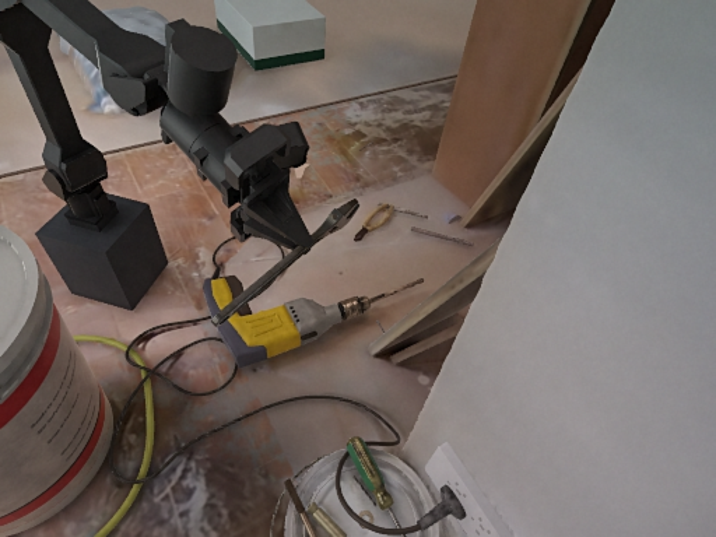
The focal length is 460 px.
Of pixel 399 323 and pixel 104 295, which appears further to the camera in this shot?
pixel 104 295

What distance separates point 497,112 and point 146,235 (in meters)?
0.816

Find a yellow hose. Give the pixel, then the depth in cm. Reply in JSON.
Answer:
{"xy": [147, 463], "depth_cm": 74.5}

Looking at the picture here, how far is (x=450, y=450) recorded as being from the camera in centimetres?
47.5

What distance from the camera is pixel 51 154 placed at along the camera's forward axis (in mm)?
716

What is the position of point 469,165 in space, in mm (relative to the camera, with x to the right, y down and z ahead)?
(292, -270, 1203)

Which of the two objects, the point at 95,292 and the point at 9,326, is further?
the point at 95,292

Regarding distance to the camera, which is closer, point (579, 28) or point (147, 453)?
point (147, 453)

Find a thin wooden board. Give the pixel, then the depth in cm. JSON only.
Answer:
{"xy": [399, 355], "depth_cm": 88.4}

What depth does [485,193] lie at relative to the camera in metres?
1.095

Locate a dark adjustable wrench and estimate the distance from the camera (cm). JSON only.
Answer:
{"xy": [340, 213], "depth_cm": 47.9}

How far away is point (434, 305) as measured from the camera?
65.5 cm

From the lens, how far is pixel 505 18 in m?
0.950

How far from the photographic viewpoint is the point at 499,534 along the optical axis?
0.428 metres

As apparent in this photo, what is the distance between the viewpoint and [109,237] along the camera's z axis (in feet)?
2.745

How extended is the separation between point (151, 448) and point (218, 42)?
648mm

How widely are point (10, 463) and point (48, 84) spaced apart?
1.637ft

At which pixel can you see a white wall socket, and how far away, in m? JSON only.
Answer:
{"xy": [444, 463], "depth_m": 0.478}

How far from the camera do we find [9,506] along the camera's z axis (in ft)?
1.977

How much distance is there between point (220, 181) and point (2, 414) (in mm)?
352

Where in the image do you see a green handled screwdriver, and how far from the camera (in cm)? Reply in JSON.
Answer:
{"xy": [362, 453], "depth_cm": 56.7}

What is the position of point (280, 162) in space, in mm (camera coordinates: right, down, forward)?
(-87, -118, 512)
